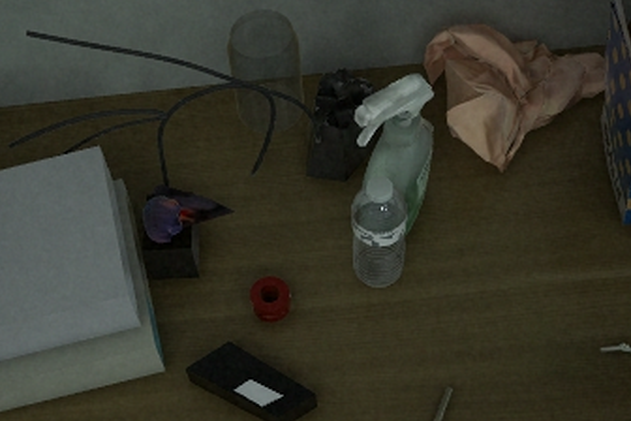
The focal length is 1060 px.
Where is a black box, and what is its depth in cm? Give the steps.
Pixel: (228, 365)
Opposite edges: (202, 357), (302, 416)
Span in pixels = sqrt((302 - 202)**2 + (416 - 357)**2) = 116 px
Physical span ~ 13.4 cm
Depth = focal length * physical span / span in pixels = 1060 * 13.4 / 116 = 122.4 cm
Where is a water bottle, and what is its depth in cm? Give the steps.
Pixel: (387, 254)
Opposite edges: (353, 236), (403, 236)
Span in pixels = 403 - 353 = 50 px
Physical span ~ 5.6 cm
Depth = focal length * physical span / span in pixels = 1060 * 5.6 / 50 = 118.7 cm
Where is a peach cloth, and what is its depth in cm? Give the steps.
Pixel: (541, 91)
Opposite edges: (469, 24), (550, 123)
Span in pixels = sqrt((550 - 469)**2 + (123 - 24)**2) = 128 px
Physical span ~ 17.0 cm
Depth = focal length * physical span / span in pixels = 1060 * 17.0 / 128 = 140.8 cm
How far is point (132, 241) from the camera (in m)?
1.301
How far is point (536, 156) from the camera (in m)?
1.368
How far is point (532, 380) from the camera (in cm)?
121.5
